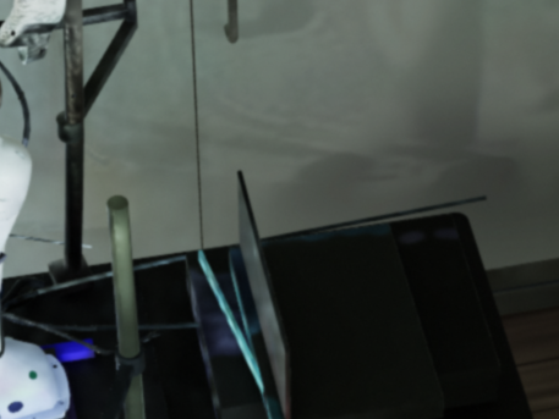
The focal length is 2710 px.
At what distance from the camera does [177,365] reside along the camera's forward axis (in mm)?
4602

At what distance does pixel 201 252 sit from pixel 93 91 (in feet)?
1.09

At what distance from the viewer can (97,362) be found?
4.59 metres

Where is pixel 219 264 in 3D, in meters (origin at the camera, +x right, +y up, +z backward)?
(-0.102, -0.094, -4.642)

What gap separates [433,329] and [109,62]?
2.311ft

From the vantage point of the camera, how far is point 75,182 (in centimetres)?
454.0

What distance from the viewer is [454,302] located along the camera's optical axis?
180.16 inches

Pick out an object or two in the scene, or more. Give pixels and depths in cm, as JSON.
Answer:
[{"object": "laptop", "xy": [303, 326], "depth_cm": 447.7}]

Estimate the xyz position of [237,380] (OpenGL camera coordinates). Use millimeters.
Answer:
(-68, -282, -4462)

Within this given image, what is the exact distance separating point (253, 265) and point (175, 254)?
360mm

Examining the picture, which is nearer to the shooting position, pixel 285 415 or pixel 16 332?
pixel 285 415

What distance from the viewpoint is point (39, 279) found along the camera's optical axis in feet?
15.50

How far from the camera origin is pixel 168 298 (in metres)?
4.71

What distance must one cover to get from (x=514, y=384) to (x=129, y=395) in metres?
0.74

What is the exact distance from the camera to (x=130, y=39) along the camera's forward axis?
4635mm

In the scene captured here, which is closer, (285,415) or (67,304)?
(285,415)

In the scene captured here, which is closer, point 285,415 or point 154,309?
point 285,415

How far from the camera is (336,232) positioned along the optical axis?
4624mm
